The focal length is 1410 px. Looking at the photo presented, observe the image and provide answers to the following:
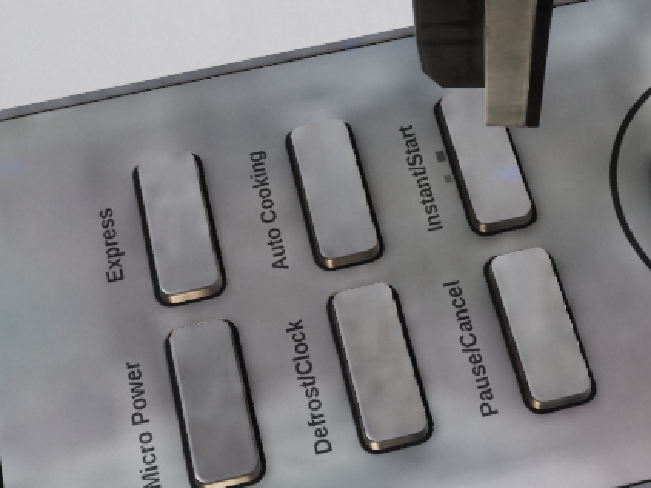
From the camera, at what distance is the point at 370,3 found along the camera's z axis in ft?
1.987

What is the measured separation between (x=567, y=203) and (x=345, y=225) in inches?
1.23

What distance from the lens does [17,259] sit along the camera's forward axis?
0.642ft

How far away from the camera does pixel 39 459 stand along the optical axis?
0.182m

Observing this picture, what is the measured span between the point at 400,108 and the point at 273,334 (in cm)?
4.0

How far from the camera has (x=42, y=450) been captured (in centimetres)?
18.2

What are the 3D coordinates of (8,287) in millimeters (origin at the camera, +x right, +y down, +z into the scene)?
(-43, 6, 194)

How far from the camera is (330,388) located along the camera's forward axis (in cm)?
18.4

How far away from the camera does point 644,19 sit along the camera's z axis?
0.686 ft

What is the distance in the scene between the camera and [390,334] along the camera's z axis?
0.185m

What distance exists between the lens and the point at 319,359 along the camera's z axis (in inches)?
7.32

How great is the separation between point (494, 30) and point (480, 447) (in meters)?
0.064

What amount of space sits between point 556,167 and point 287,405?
0.169 ft

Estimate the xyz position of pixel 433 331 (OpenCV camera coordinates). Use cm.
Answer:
(1.4, 1.2, 18.7)

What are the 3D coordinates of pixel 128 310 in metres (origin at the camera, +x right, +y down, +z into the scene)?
(-0.026, 0.009, 0.191)

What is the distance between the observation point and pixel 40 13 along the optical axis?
61.3cm

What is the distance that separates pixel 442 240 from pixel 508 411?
0.026 meters
